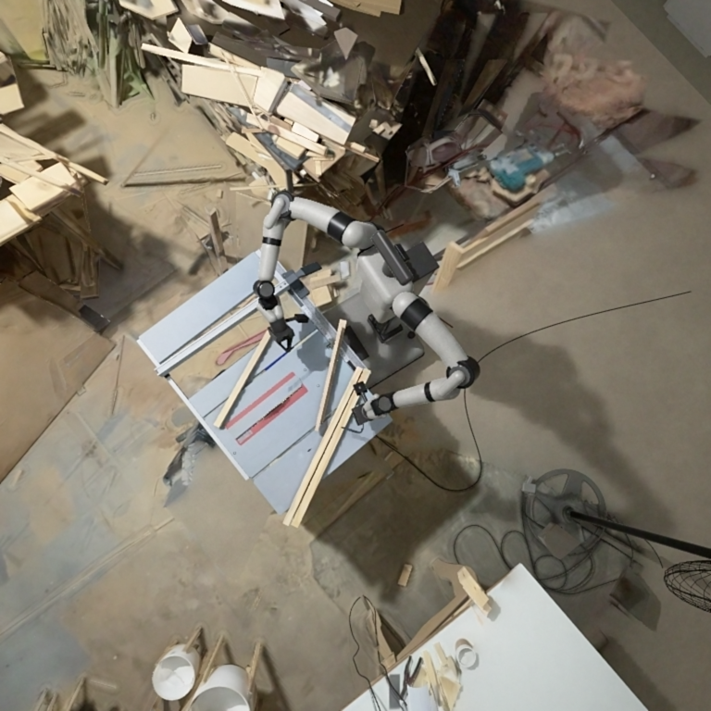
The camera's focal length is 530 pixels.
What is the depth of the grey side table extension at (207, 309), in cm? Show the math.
Physical size ~ 13.8 cm
Edge pixels: (196, 294), (217, 322)
Apparent size = sqrt((217 - 196)**2 + (322 - 294)**2) = 35 px
Depth = focal length * physical size / apparent size = 530 * 13.8 / 35 = 209.0 cm
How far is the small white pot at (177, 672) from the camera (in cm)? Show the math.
Physical size ~ 18.7 cm
Edge pixels: (164, 653), (199, 671)
Apparent size = sqrt((199 - 164)**2 + (671 - 653)**2) = 39 px
Depth = focal length * physical size / apparent size = 530 * 18.7 / 39 = 254.1 cm
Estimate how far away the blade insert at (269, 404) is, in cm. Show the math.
Physical size ~ 33.7 cm
Edge pixels: (232, 435), (301, 380)
Apparent size = sqrt((301 - 232)**2 + (435 - 380)**2) = 88 px
Depth = focal length * physical size / apparent size = 530 * 33.7 / 88 = 203.0 cm
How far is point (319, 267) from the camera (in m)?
2.113
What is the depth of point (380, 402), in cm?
172.2
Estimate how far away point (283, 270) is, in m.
2.147
